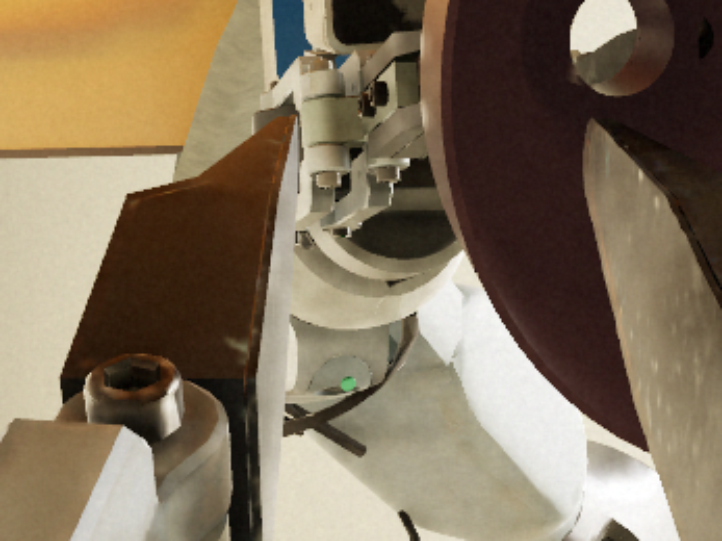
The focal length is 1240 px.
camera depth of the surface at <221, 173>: 10.5 cm
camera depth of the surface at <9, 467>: 5.4 cm
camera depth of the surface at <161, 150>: 163.0 cm
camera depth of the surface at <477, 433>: 54.8 cm
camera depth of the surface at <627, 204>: 11.2 cm
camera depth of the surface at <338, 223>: 31.1 cm
